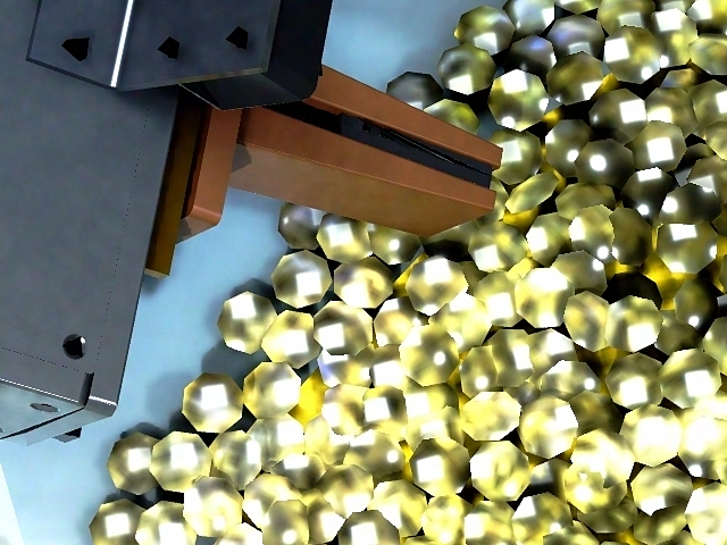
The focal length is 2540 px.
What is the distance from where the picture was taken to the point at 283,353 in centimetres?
52.7

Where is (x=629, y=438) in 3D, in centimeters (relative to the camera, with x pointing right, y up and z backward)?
(5.3, -3.3, -50.9)

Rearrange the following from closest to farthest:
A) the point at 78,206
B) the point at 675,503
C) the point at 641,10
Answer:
the point at 78,206 → the point at 675,503 → the point at 641,10

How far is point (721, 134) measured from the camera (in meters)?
0.530

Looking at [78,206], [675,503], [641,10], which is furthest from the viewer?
[641,10]

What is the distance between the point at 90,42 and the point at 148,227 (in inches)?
1.38

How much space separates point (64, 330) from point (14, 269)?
14mm

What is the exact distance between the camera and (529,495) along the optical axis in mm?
513

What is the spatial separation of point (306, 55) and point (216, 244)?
0.307ft

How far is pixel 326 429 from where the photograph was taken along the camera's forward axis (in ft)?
1.706

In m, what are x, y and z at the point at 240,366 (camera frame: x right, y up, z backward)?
(-0.026, -0.020, -0.531)

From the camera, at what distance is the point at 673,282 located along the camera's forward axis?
0.530m

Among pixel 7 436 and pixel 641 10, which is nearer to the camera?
pixel 7 436

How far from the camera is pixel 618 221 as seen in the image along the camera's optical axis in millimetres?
525

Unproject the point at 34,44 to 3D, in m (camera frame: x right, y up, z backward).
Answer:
(-0.059, 0.041, -0.456)

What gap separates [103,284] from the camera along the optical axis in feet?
1.495

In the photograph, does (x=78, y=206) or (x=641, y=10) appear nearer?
(x=78, y=206)

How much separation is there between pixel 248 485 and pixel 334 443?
2.0 centimetres

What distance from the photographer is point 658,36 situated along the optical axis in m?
0.543

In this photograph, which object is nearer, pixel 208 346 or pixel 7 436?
pixel 7 436

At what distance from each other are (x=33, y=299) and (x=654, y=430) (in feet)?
0.437

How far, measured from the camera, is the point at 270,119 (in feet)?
1.605

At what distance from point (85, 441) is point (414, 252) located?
3.11 inches
